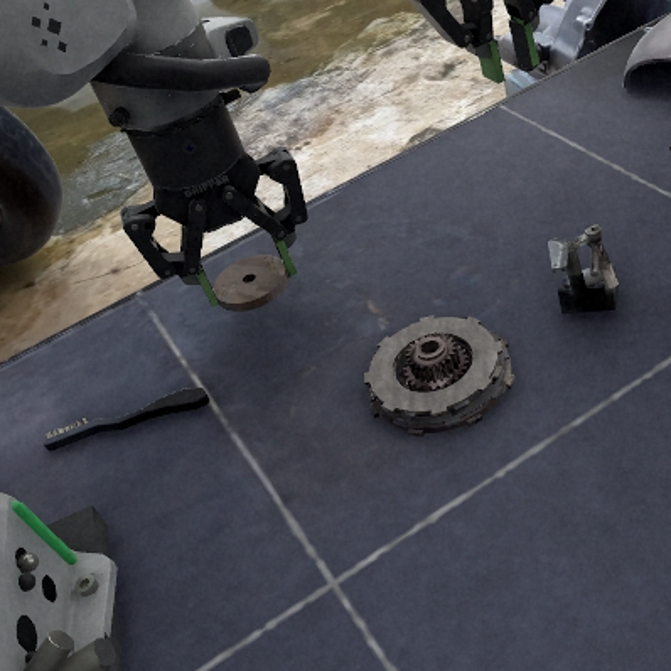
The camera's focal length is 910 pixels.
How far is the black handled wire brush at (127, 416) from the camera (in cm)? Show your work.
Actual size ≈ 13.4 cm
Edges: (44, 441), (207, 394)
Size in pixels = √((207 - 44)² + (441 - 394)²) = 170 px
Distance = focal length × actual size / size in pixels = 910 × 13.4 / 170 = 71.7 cm
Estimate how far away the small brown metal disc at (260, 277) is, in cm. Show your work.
Actual size ≈ 6.2 cm
Edges: (217, 299), (284, 266)
Size in pixels = √((284 - 217)² + (299 - 266)²) = 75 px
Distance = focal length × actual size / size in pixels = 910 × 6.2 / 75 = 75.2 cm
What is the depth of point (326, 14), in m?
1.722
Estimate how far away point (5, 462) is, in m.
0.727
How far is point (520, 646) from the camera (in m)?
0.518
